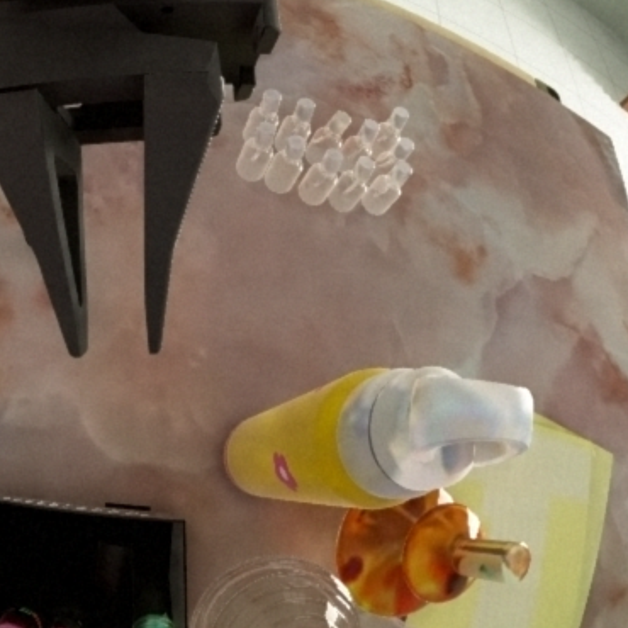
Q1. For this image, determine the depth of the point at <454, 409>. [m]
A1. 0.109

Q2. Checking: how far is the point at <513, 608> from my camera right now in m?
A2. 0.312

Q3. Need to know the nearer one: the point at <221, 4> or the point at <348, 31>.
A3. point at <221, 4>

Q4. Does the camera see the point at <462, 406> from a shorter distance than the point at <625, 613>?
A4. Yes

